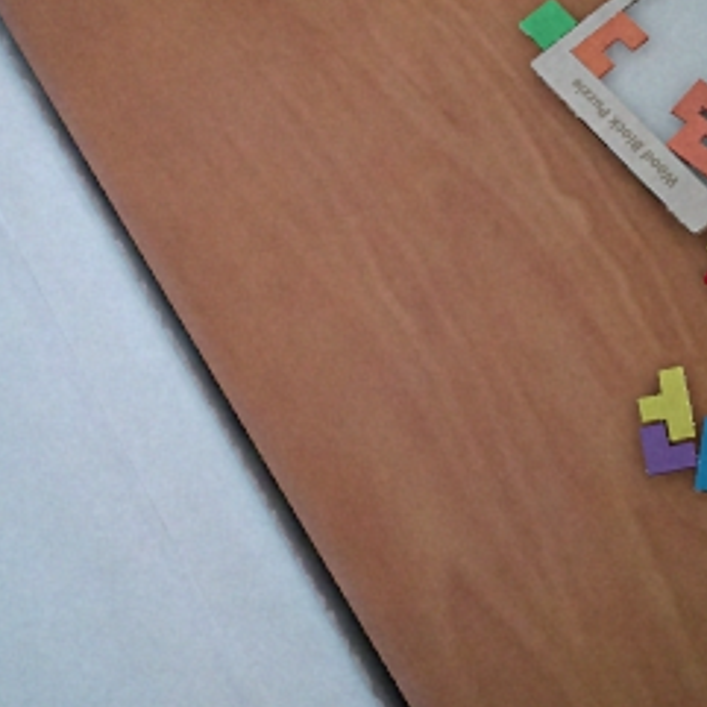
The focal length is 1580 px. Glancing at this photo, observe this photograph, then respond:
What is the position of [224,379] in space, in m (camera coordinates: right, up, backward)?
(-0.085, -0.017, -1.066)

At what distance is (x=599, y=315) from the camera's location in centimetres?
99.5

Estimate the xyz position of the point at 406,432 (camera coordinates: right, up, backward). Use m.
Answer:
(0.034, -0.050, -1.012)

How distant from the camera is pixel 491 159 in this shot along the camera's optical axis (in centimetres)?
105.8

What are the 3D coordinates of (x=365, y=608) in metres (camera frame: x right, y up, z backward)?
(0.008, -0.154, -0.982)

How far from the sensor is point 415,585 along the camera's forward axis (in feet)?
3.204

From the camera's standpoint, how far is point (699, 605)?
91.7 centimetres

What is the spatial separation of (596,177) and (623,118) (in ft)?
0.140

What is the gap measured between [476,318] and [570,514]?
0.144 metres

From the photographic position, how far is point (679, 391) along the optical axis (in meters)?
0.957

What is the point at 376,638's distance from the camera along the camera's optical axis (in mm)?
973

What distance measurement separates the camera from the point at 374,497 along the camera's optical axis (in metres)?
1.004

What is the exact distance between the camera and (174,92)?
1.161 meters

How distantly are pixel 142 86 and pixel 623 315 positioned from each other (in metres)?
0.412

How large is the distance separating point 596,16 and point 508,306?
0.706 feet

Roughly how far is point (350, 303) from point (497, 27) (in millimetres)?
223

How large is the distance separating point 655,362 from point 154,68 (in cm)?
44.7

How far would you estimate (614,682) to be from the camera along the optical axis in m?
0.919

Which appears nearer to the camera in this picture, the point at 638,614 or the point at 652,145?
the point at 638,614
